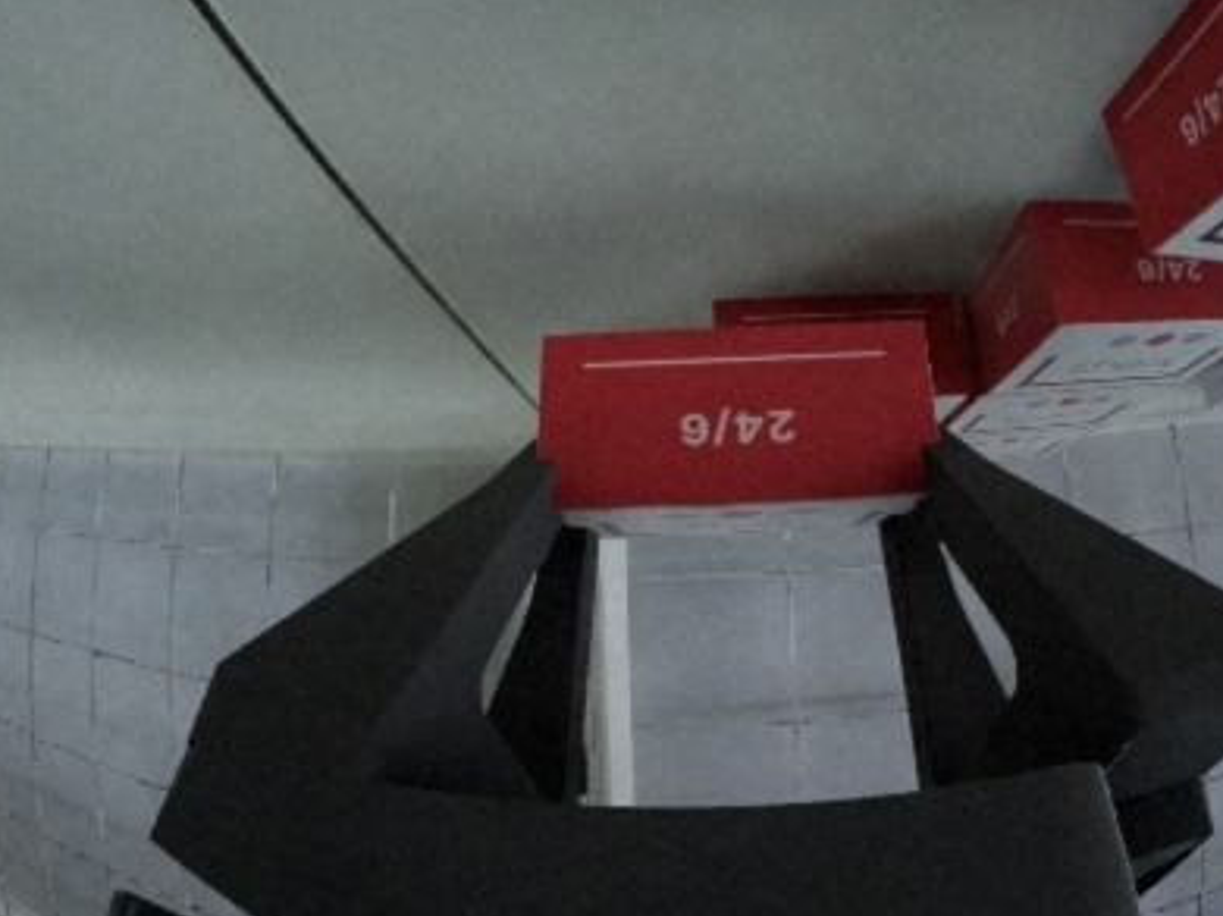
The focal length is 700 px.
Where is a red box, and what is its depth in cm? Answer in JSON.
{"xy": [776, 390], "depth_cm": 9.1}
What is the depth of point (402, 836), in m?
0.036
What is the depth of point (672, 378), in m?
0.092
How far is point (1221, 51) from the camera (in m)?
0.062
